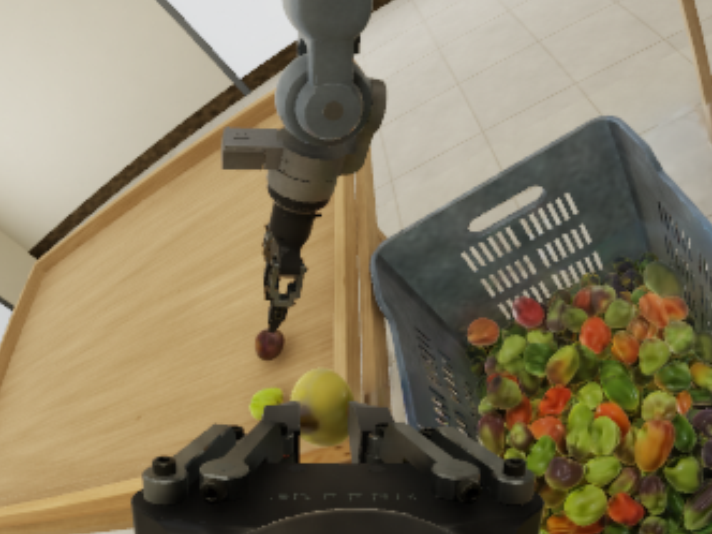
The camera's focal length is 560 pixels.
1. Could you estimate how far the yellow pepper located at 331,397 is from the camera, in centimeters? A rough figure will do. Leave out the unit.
21
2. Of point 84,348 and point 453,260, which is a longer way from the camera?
point 84,348
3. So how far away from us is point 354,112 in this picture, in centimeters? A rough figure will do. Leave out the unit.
50
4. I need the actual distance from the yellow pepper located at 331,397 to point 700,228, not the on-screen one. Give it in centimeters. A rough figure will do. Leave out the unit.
51
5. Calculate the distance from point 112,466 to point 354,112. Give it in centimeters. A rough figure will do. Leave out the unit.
70
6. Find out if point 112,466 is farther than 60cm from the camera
yes
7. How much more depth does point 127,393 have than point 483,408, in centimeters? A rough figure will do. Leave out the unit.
18
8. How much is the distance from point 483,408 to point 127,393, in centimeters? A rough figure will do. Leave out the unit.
61
